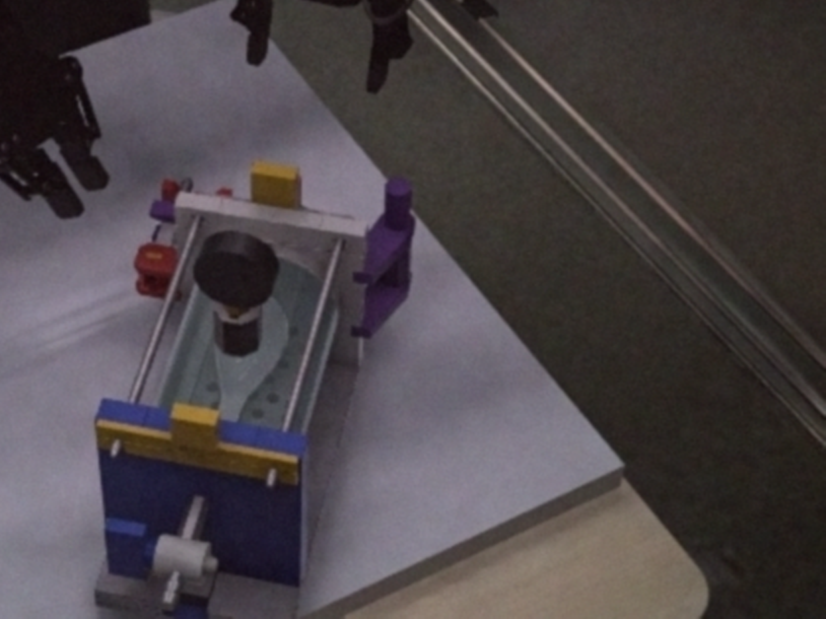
is the gauge over 2 centimetres wide
Yes
please estimate depth for the gauge
About 108.8 centimetres
Looking at this photo, what's the depth of the yellow block at 263,178?
About 117.4 centimetres
